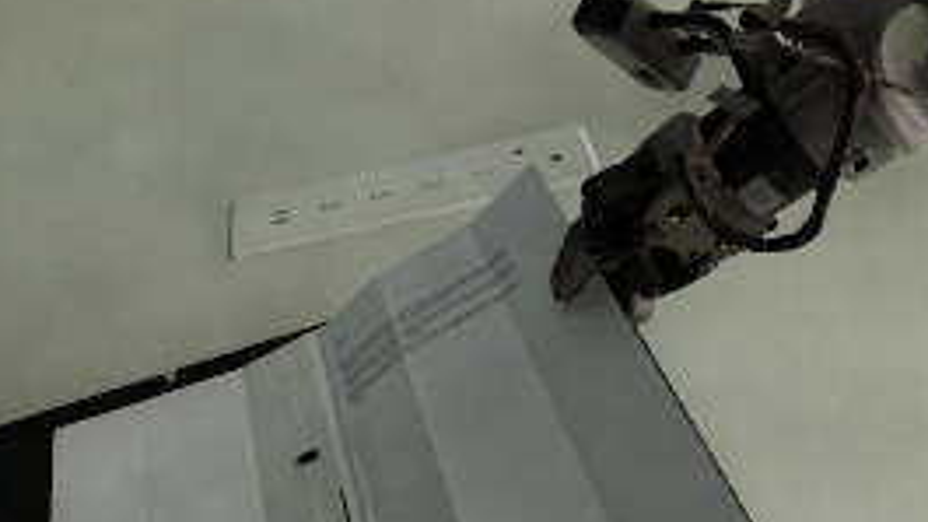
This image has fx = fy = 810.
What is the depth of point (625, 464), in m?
0.384
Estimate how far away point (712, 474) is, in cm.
35.3
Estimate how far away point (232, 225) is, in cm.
64.5
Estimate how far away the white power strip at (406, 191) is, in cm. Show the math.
Physical span ≈ 29.8 cm
Edges: (228, 231), (591, 151)
Span in the image = √((591 - 228)² + (231 - 151)²) = 372 px
Depth = focal length · physical span / span in the image = 810 · 29.8 / 372 = 64.9 cm
